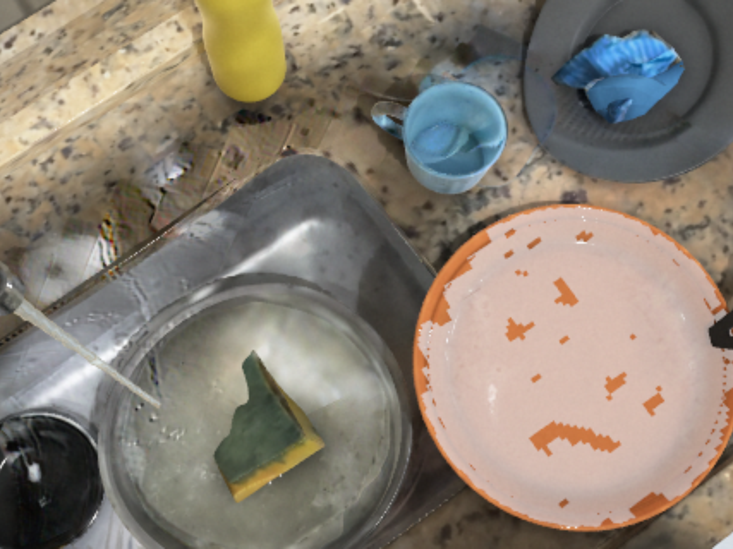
How long would a straight line from the surface at (539, 67) to the light blue mug at pixel (464, 122) be? -> 0.077 m
Checking: how far is the light blue mug at pixel (464, 122) from my camera right now? -> 0.894 m
Depth of the orange-rimmed plate at pixel (514, 380) from the viewer? -> 0.852 m
Judge whether the blue cloth at pixel (630, 91) lies more than 2 m away from the camera. Write 1 for yes and 0 for no. -> 0
What depth does the camera see the surface at (393, 124) at? -> 0.877 m
Checking: how far is the surface at (170, 261) from my camera right now? -> 0.972 m
I need to know: is the surface at (88, 536) over 0.43 m from the camera? Write 1 for yes and 0 for no. -> 1
How far is the surface at (539, 67) from where the picture was taken? -> 0.902 m
